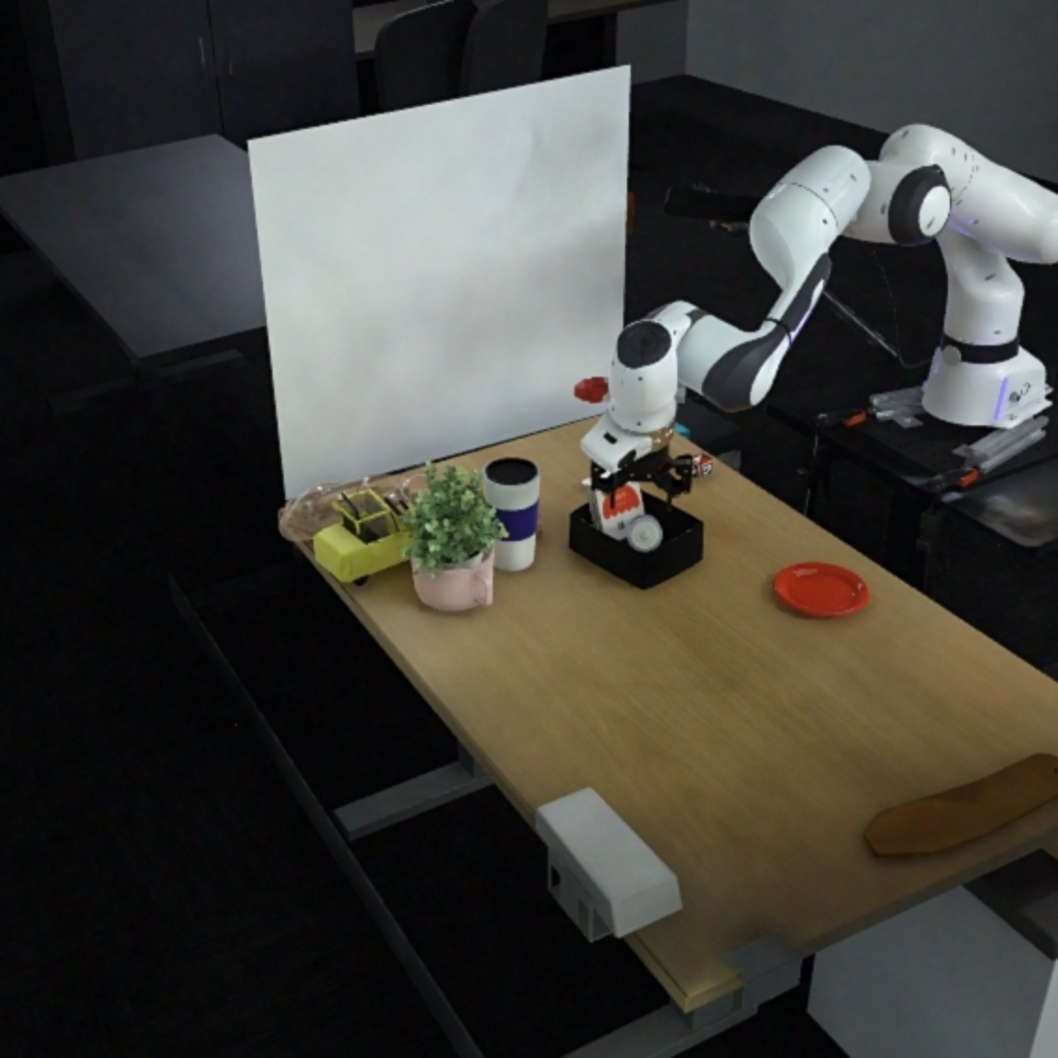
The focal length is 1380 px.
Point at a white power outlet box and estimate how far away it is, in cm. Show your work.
Location: (627, 879)
Opposite edges: (548, 803), (646, 925)
Apparent size = sqrt((646 - 548)**2 + (925 - 803)**2) = 156 px
Real size ~ 18.2 cm
Distance = focal length * real size / apparent size = 1380 * 18.2 / 156 = 161.0 cm
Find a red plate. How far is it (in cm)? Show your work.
Location: (797, 584)
Opposite edges: (772, 588), (867, 588)
Apparent size = 867 - 772 = 95 px
Real size ~ 13.5 cm
Distance = focal length * real size / apparent size = 1380 * 13.5 / 95 = 196.1 cm
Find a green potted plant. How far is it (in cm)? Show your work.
Location: (441, 543)
Opposite edges: (427, 479), (465, 569)
Apparent size = sqrt((465 - 427)**2 + (569 - 479)**2) = 98 px
Real size ~ 14.3 cm
Distance = focal length * real size / apparent size = 1380 * 14.3 / 98 = 201.4 cm
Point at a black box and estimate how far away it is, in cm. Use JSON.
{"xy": [682, 527], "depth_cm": 215.4}
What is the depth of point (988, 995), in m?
1.788
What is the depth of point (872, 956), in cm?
199.7
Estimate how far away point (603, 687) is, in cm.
189.1
